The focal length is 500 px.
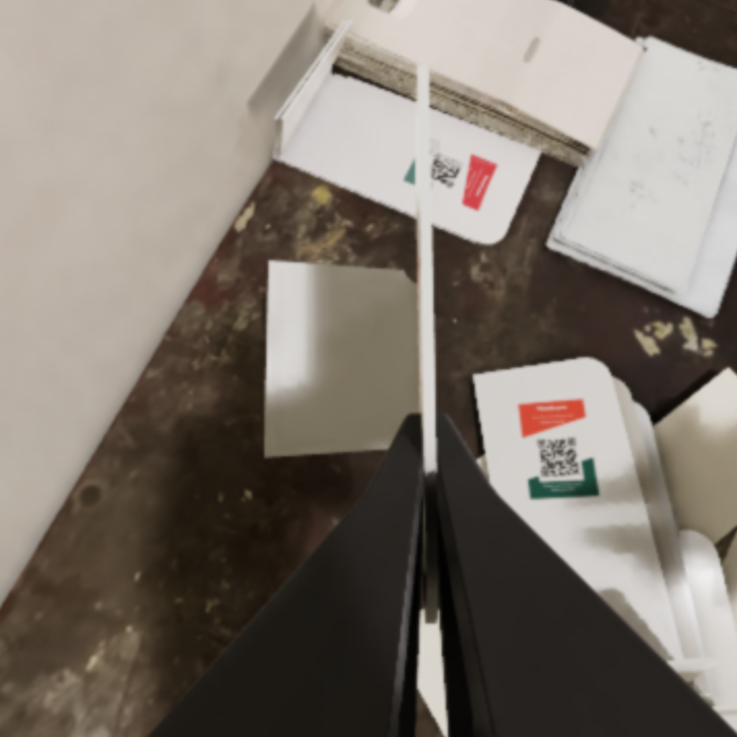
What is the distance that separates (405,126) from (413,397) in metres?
0.26

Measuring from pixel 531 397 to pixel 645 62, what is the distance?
31.8cm

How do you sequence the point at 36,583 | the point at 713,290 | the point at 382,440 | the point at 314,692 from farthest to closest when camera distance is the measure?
the point at 36,583 > the point at 713,290 > the point at 382,440 > the point at 314,692

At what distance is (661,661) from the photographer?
0.04m

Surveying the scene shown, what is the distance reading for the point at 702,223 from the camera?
367 mm

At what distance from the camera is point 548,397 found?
0.36 m

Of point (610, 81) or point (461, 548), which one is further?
point (610, 81)

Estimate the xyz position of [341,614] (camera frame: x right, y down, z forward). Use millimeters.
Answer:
(-2, 23, 54)

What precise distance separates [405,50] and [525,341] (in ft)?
0.85

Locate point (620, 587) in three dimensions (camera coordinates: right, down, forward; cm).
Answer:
(16.6, 13.8, 33.0)

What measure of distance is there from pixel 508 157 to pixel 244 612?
405 mm

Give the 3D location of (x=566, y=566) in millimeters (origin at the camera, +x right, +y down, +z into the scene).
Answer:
(23, 21, 57)

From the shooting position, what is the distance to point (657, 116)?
1.254 ft

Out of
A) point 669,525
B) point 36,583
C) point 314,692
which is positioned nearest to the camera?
point 314,692

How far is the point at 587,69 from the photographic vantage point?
1.207 ft

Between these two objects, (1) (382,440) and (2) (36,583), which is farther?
(2) (36,583)

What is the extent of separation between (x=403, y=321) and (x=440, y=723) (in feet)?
0.88

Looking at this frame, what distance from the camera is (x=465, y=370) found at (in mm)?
391

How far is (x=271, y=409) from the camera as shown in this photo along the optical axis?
0.876 ft

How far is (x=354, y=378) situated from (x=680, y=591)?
253 mm

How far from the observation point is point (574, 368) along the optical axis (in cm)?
36.2

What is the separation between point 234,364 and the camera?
414 millimetres

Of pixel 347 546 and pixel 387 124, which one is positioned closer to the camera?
pixel 347 546
